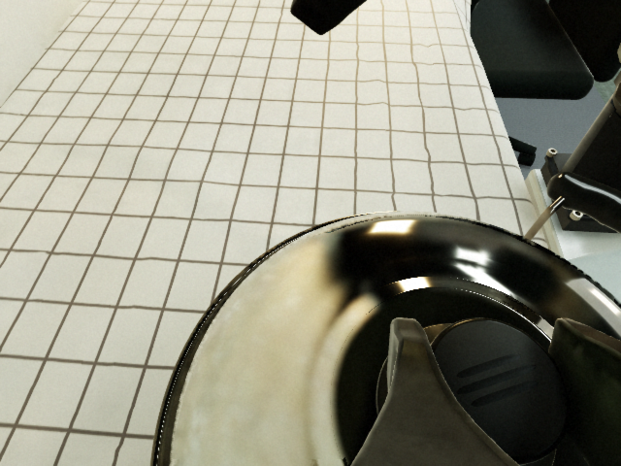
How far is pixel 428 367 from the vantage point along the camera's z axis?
82 millimetres

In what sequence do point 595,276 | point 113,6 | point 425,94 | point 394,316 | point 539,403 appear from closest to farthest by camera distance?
1. point 539,403
2. point 394,316
3. point 595,276
4. point 425,94
5. point 113,6

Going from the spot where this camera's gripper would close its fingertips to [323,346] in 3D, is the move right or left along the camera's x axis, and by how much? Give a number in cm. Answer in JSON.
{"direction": "left", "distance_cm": 4.2}

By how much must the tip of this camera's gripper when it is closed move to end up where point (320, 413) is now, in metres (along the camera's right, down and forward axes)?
(-0.044, 0.026, 0.015)

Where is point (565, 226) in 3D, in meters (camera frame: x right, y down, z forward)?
(0.227, -0.006, 0.359)

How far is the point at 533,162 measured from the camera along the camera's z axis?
1.44 metres

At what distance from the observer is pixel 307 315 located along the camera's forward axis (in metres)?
0.15

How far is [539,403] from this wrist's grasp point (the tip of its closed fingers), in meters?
0.02

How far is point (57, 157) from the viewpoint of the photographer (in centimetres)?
44.0

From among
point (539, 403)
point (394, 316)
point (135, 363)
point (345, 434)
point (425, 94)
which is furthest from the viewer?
point (425, 94)

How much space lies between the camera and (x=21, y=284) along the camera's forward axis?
0.35 meters

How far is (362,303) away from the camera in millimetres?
151

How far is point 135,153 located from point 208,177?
9.1 cm

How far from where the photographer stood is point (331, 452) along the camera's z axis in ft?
0.40

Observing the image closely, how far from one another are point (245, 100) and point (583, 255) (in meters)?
0.40

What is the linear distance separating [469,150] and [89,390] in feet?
1.38

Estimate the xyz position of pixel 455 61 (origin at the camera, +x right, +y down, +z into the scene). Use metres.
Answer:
(0.197, -0.232, 0.545)

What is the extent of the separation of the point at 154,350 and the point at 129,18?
1.783ft

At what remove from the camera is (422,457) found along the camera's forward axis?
0.167 feet

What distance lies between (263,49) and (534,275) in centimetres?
51.5

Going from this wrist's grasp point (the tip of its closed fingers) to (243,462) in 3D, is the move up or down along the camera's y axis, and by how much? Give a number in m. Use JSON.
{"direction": "down", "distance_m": 0.040}

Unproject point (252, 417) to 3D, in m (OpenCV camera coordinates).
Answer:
(-0.019, 0.061, 0.133)

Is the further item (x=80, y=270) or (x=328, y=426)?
(x=80, y=270)

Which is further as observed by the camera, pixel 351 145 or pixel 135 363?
pixel 351 145

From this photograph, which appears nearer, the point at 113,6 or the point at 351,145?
the point at 351,145

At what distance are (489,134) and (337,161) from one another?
181mm

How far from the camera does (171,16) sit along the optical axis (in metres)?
0.62
